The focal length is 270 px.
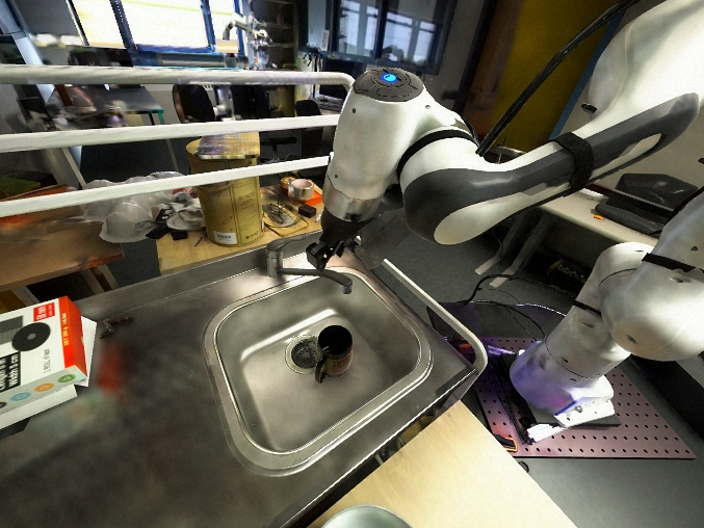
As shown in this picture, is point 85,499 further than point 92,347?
No

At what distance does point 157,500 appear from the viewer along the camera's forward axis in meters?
0.39

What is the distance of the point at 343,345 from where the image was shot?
76.2cm

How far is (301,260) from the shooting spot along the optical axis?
2.708 feet

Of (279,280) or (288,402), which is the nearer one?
(288,402)

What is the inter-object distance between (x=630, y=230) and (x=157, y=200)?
240.5 cm

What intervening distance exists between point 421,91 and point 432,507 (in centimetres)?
55.7

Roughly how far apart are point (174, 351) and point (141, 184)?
34.5 centimetres

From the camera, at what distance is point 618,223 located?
166.9 centimetres

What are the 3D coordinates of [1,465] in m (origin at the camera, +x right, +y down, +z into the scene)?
(-0.533, 0.303, 0.392)

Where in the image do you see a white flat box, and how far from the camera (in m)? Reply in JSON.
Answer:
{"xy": [5, 425], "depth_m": 0.423}

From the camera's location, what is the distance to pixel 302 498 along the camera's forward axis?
0.42 m

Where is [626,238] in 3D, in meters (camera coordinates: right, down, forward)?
(1.449, -0.144, 1.541)

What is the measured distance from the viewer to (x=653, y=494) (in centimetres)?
63.0

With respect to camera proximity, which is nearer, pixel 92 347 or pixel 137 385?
pixel 137 385

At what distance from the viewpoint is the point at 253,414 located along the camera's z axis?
2.020 ft

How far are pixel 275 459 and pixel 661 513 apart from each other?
77.8cm

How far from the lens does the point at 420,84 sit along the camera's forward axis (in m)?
0.27
